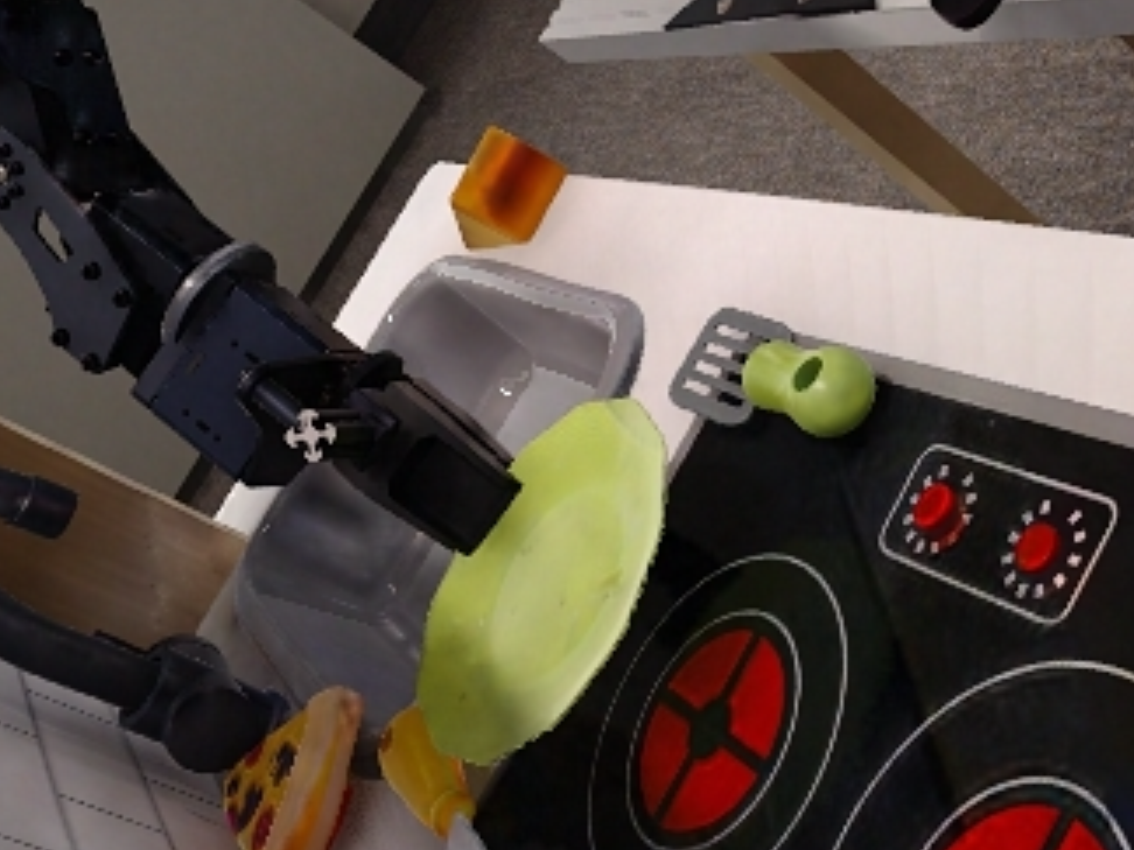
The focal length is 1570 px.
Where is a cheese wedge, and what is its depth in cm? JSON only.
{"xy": [516, 208], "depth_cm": 62.9}
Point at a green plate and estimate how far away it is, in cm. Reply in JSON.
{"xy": [575, 547], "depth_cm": 40.1}
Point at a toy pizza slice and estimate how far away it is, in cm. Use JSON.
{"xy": [292, 830], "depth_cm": 48.6}
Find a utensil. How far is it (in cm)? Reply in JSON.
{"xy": [432, 795], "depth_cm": 43.5}
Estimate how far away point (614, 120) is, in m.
2.188
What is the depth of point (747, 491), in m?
0.418
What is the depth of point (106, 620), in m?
0.672
